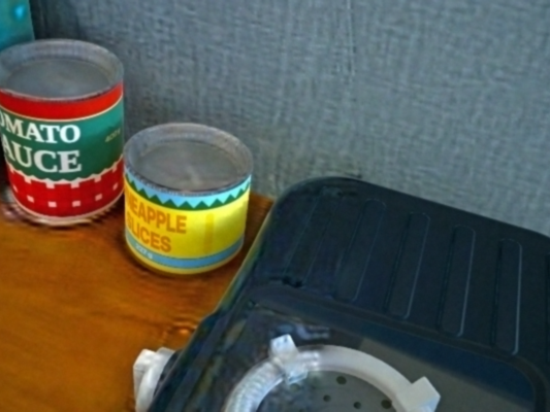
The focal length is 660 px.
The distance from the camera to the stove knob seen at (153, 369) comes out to 26.9 centimeters.
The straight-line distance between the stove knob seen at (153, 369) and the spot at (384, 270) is 11.7 centimeters.
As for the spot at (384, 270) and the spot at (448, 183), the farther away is the spot at (448, 183).
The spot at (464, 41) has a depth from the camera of 31.8 centimeters.
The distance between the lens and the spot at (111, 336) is 31.8 centimeters.
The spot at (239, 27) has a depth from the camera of 36.0 centimeters.
